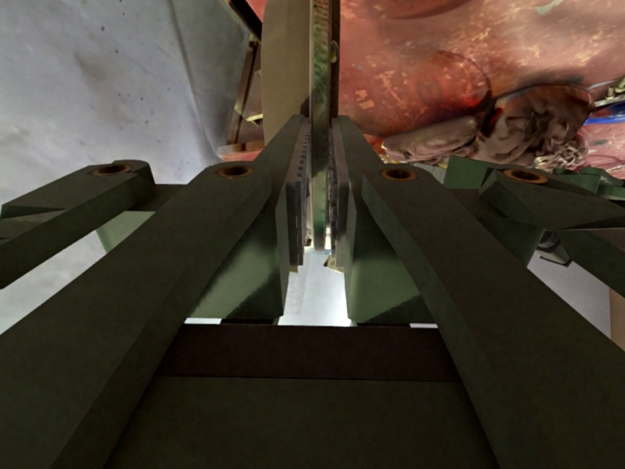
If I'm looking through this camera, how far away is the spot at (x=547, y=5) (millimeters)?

~266 mm

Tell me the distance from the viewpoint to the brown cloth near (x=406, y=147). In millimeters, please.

~481 mm

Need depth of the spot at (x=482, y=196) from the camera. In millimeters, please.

~48 mm

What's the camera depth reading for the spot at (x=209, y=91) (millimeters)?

~725 mm

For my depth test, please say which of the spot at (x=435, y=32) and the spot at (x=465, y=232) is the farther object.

the spot at (x=435, y=32)

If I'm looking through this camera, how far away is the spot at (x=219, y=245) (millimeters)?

~32 mm

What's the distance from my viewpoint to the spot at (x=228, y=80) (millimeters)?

~778 mm

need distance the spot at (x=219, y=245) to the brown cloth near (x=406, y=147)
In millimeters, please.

~502 mm

